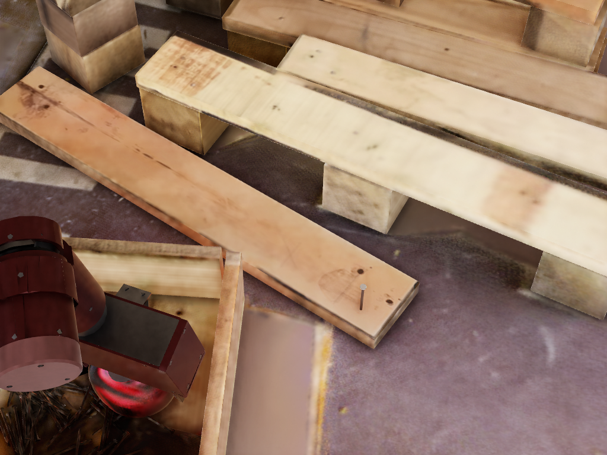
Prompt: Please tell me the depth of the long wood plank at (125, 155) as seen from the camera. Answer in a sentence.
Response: It's 114.9 cm away.

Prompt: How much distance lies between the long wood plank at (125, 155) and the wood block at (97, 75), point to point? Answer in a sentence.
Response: My estimate is 13.6 cm.

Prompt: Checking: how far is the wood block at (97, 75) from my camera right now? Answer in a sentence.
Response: The depth is 122.3 cm.

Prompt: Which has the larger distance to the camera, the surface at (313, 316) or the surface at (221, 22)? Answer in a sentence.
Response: The farther one is the surface at (221, 22).

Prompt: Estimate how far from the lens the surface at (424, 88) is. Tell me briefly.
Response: 111.5 cm, roughly.

